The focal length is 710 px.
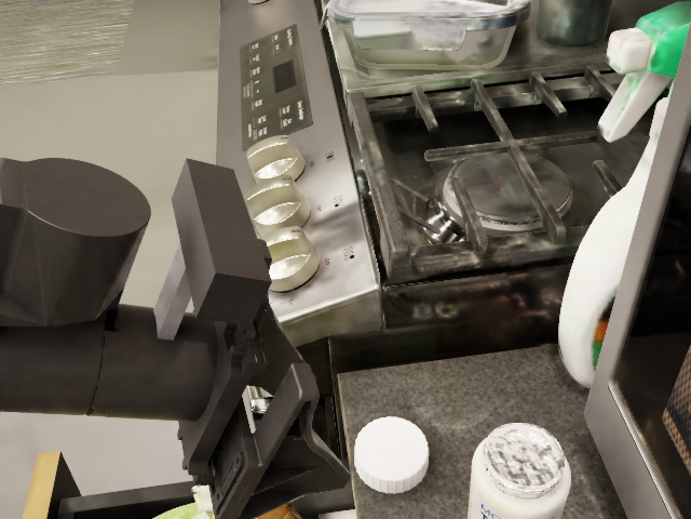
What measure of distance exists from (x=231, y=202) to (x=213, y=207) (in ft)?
0.041

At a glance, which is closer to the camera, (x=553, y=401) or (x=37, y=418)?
(x=553, y=401)

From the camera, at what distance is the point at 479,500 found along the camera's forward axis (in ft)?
1.267

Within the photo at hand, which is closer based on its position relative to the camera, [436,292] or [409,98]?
[436,292]

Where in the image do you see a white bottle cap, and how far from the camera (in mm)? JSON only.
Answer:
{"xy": [391, 449], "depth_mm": 485}

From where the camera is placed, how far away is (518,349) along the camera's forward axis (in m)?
0.568

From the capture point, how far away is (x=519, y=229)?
60.1cm

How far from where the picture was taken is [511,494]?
370 millimetres

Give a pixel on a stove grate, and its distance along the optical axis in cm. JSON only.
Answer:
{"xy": [512, 248], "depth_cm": 52.8}

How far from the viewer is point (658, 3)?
0.832 metres

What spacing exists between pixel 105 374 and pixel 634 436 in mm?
293

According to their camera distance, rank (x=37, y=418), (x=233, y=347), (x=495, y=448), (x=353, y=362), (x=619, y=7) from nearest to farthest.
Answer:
(x=233, y=347)
(x=495, y=448)
(x=353, y=362)
(x=619, y=7)
(x=37, y=418)

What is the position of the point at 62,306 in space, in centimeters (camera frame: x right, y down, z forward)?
(-11.8, 1.9, 29.4)

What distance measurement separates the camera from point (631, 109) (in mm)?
390

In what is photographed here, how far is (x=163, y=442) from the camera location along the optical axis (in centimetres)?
153.7

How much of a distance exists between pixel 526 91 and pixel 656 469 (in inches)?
16.62

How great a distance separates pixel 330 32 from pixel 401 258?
39.1cm

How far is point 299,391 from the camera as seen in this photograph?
1.067 feet

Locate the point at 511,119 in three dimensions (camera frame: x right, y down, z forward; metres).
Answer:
(0.182, -0.153, 0.778)

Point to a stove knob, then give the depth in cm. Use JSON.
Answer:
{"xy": [273, 214], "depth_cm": 59.2}
